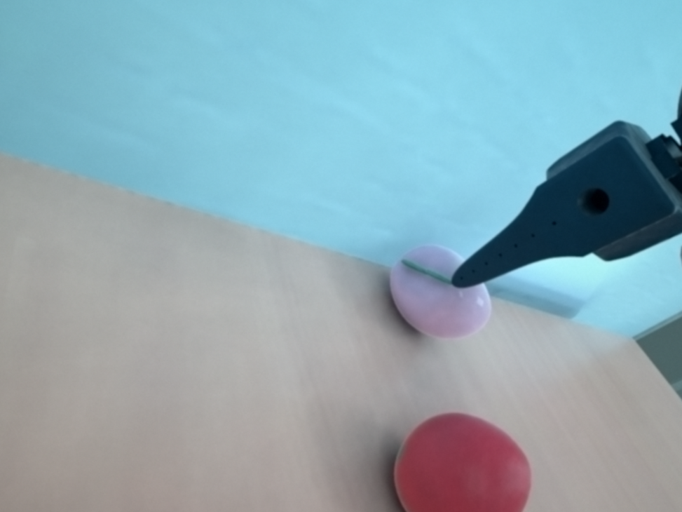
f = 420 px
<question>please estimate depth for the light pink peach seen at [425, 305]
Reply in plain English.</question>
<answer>Roughly 250 mm.</answer>
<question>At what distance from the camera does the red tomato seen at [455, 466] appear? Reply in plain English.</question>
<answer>About 158 mm from the camera.</answer>
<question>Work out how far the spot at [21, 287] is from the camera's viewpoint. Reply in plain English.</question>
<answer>134 mm.</answer>
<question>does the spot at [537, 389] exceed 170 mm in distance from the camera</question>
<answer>yes</answer>
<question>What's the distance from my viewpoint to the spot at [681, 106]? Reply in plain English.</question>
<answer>It's roughly 158 mm from the lens.</answer>
